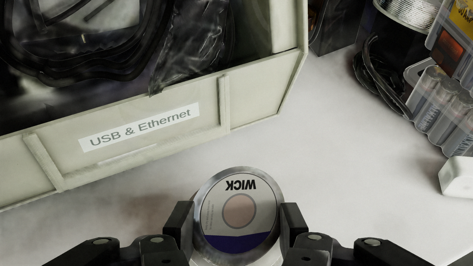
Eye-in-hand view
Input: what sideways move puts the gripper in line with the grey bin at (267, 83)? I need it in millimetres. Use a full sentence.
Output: With respect to the gripper tips, the lateral displacement of the grey bin at (267, 83) is 19 millimetres to the right.
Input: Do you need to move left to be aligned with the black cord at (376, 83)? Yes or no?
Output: No.
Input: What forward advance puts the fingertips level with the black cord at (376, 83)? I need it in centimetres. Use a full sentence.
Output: The black cord at (376, 83) lies ahead of the gripper tips, along the gripper axis, by 15.1 centimetres.
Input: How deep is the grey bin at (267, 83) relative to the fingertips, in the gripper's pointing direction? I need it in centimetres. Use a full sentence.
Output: The forward distance from the fingertips along the tool axis to the grey bin at (267, 83) is 6.9 centimetres.
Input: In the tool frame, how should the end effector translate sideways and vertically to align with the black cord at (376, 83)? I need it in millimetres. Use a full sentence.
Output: To center the black cord at (376, 83) on the tool axis, the gripper moves 111 millimetres to the right and 59 millimetres up.
